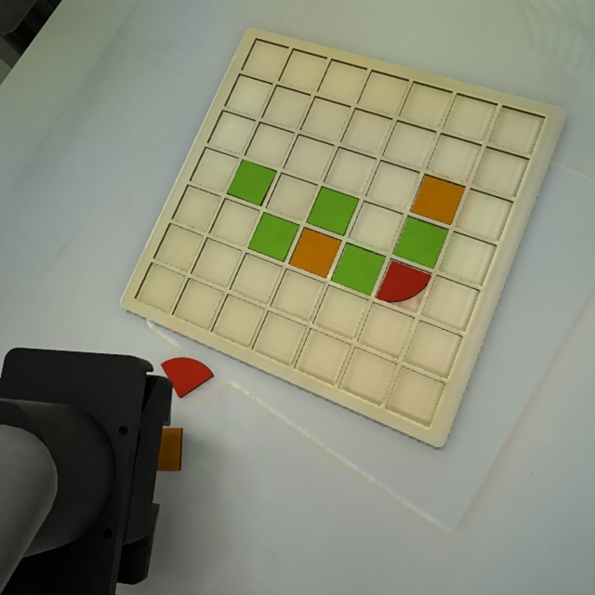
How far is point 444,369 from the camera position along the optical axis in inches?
13.46

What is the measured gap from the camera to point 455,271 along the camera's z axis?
354 millimetres

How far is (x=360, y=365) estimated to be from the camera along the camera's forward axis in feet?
1.152

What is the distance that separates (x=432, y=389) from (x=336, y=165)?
0.510 ft

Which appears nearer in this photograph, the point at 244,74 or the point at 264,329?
the point at 264,329

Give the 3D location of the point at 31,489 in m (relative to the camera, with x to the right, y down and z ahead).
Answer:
(-0.081, 0.058, 0.178)

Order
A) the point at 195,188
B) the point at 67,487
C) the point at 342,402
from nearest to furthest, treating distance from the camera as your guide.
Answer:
the point at 67,487 → the point at 342,402 → the point at 195,188

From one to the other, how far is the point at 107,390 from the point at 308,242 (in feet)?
0.555

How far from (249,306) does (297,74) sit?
0.165m

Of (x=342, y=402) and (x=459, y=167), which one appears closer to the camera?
(x=342, y=402)

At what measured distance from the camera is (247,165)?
39.1cm

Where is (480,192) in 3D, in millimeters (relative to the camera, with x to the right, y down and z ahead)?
(113, -65, 362)

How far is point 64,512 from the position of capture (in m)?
0.205

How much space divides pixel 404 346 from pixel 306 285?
0.072 meters

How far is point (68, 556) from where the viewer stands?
0.233 m

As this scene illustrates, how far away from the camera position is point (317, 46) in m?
0.403

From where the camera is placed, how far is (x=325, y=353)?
0.356 metres

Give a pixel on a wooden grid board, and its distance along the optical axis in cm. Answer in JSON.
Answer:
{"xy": [194, 240], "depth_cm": 38.9}
